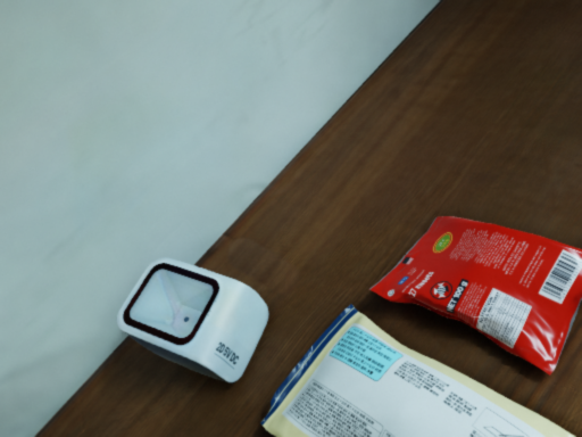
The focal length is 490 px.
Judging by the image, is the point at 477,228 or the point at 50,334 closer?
the point at 477,228

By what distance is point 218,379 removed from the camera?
1.582 ft

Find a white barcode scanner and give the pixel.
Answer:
(174,310)

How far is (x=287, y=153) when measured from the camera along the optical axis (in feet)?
2.23

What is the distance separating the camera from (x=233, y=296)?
48.4 centimetres

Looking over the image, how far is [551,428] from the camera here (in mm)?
329

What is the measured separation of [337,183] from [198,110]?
0.19 m

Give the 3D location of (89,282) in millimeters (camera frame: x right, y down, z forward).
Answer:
(-226, 72, 552)

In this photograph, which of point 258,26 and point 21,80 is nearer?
point 21,80

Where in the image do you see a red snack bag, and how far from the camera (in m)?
(518,295), 0.392 m

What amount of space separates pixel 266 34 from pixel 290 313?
33.8 cm

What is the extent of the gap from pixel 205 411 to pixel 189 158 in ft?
0.93

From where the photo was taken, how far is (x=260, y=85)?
620 mm

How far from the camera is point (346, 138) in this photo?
66.3 cm

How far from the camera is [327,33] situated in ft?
2.18

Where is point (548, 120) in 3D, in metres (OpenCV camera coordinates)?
(0.273, -0.104, 0.522)

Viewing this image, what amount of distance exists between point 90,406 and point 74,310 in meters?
0.11

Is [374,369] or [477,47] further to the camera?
[477,47]

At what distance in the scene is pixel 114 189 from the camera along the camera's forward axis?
538mm
